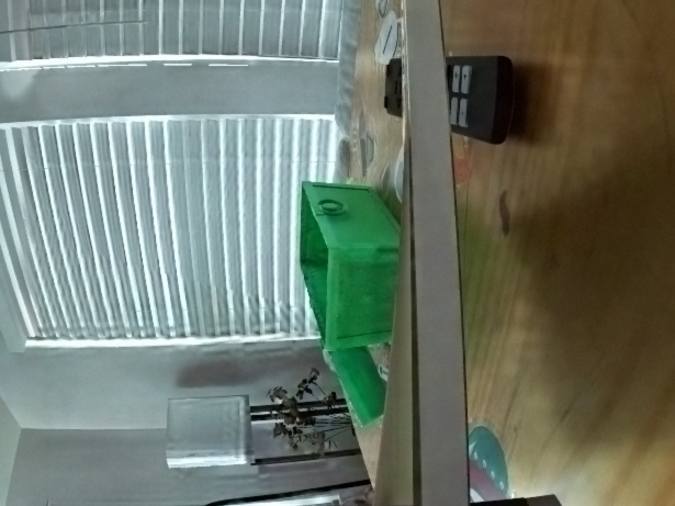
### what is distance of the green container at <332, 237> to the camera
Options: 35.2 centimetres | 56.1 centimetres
35.2 centimetres

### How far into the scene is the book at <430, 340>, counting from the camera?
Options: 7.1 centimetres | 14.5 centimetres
7.1 centimetres

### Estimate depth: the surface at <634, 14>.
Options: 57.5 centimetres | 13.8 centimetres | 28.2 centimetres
13.8 centimetres

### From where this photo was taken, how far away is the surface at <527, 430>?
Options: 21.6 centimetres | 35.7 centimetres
21.6 centimetres

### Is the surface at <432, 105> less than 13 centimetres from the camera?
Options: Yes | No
Yes

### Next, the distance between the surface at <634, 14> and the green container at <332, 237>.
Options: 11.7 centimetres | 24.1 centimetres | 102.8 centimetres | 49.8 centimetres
24.1 centimetres

